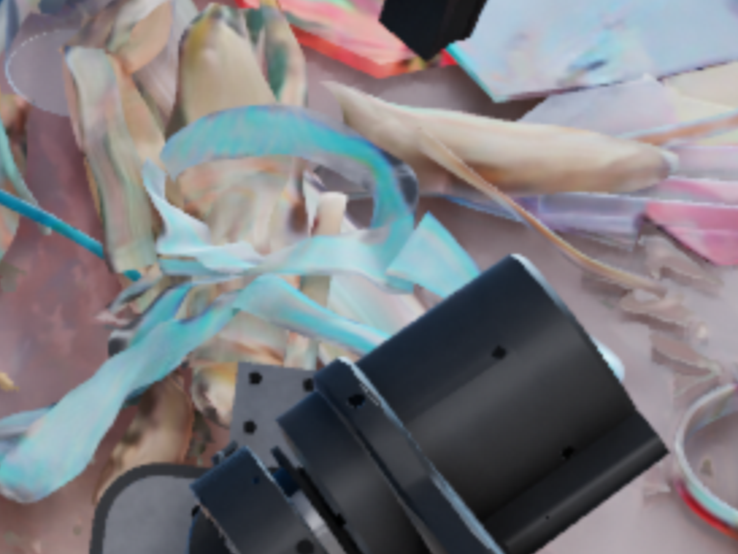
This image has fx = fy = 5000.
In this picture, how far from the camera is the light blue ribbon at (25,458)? 5 ft
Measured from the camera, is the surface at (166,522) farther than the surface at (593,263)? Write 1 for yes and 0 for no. 0
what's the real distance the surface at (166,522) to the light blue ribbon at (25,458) 1 ft
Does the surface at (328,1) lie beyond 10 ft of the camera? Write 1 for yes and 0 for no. 0
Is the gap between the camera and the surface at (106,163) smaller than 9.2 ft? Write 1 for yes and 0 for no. 1
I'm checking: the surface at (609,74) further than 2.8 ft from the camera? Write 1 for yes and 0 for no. 1
